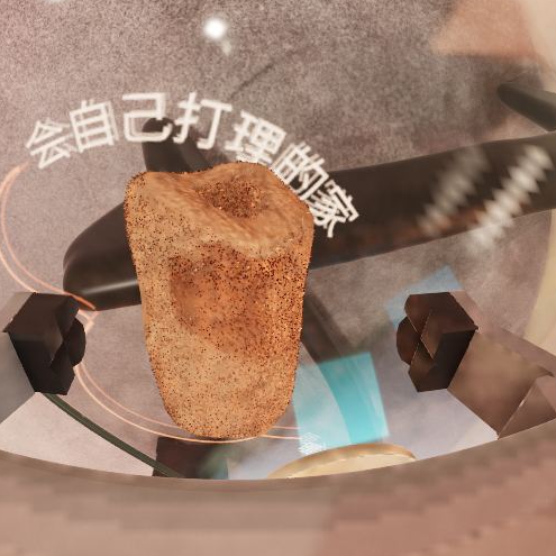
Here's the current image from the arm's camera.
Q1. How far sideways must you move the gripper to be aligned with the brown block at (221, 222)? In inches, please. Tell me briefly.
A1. About 0.3 inches to the left, I think.

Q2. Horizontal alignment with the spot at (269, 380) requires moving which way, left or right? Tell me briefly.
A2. Going by the photo, right.

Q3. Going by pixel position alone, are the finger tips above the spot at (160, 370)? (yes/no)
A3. Yes.

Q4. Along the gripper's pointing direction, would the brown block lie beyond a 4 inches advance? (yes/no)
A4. No.

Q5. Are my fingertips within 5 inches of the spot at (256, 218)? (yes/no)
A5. Yes.

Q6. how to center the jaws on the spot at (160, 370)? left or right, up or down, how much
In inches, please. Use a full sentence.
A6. The offset is 1.8 inches to the left and 4.2 inches down.

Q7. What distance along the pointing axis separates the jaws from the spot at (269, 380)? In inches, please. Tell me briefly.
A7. Estimated 3.3 inches.

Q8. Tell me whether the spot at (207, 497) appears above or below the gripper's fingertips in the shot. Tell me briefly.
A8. In the shot, the spot at (207, 497) is below the gripper's fingertips.

